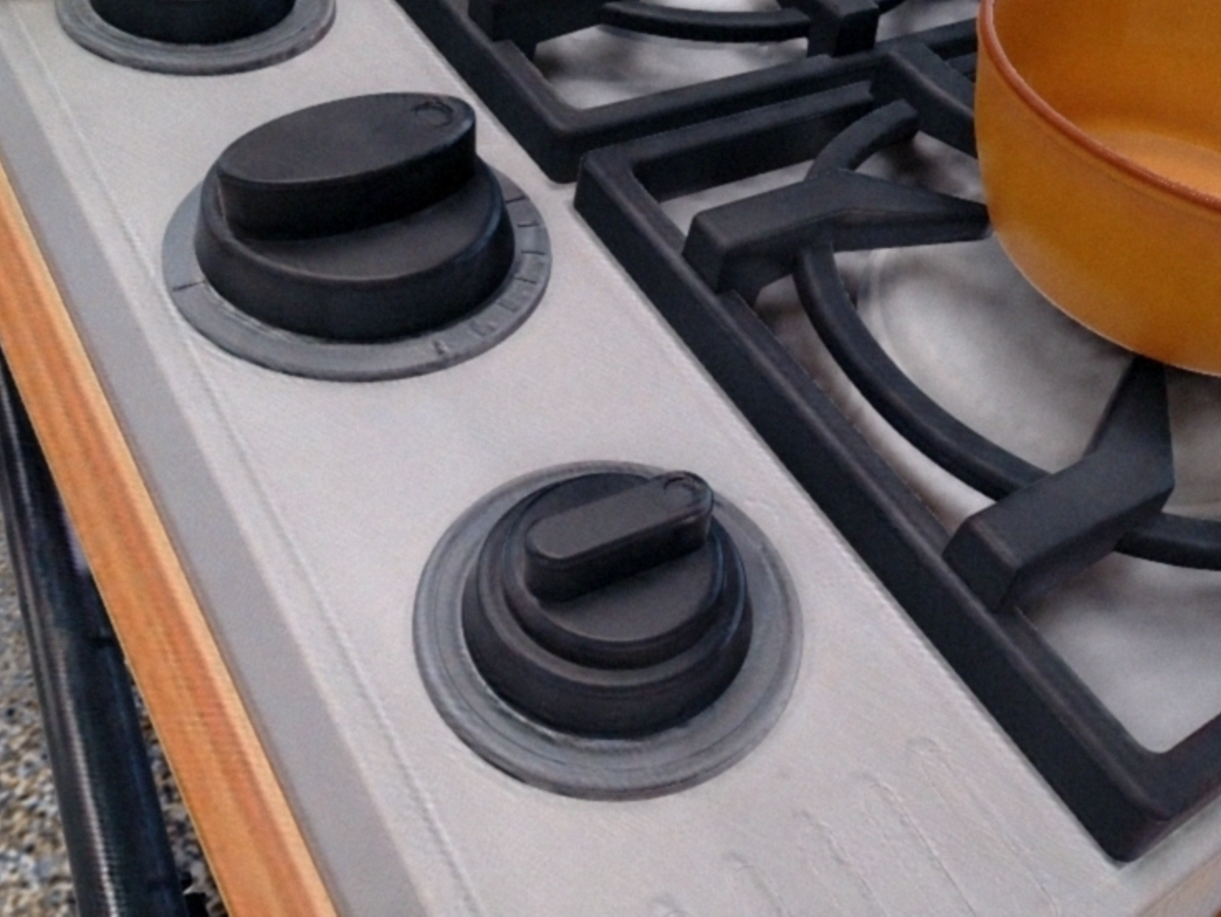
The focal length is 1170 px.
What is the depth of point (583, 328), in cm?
18.4
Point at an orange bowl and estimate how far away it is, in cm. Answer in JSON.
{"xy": [1147, 189], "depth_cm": 14.2}
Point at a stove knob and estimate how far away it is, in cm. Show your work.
Pixel: (328, 252)
Endpoints: (196, 261), (499, 185)
Span in the image = sqrt((499 - 196)^2 + (261 - 185)^2) = 312 px
Physical span ≈ 4.6 cm
Depth = focal length * physical span / span in the image = 1170 * 4.6 / 312 = 17.2 cm
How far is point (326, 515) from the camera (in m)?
0.154
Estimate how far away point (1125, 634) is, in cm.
16.1
